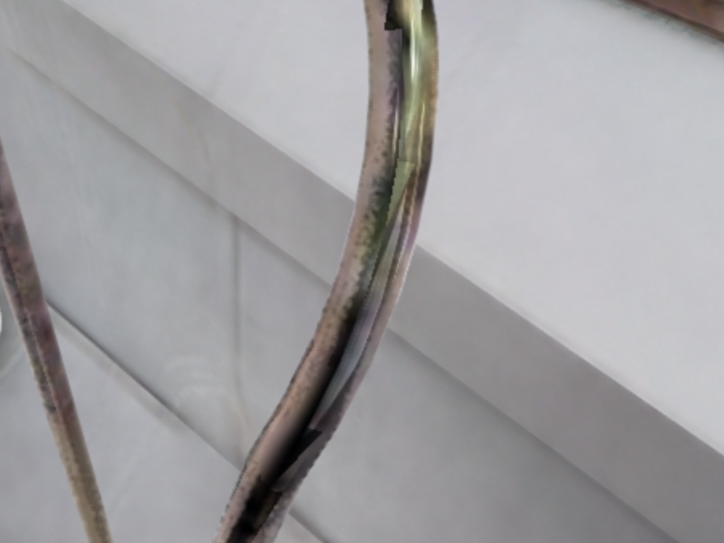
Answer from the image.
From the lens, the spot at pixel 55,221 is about 0.321 meters away.
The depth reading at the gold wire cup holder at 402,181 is 0.057 meters.
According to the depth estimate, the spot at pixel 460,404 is 0.220 meters from the camera.
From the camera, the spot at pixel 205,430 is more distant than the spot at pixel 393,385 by 0.105 meters.
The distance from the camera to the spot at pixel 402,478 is 0.261 meters.
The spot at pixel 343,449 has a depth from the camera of 0.275 meters.
